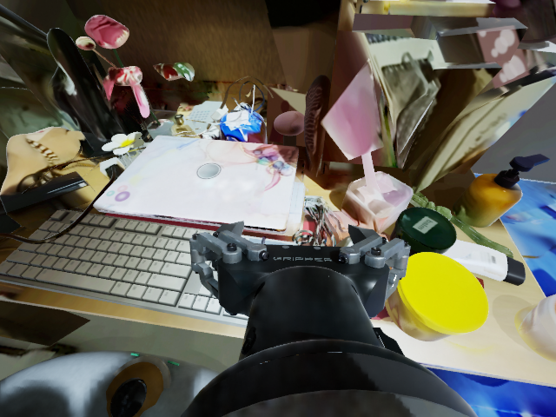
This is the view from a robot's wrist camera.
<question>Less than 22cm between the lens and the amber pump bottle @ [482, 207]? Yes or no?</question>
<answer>no</answer>
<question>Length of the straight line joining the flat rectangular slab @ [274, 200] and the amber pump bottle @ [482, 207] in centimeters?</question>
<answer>34.9</answer>
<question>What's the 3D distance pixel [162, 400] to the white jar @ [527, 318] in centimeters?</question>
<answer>48.3</answer>
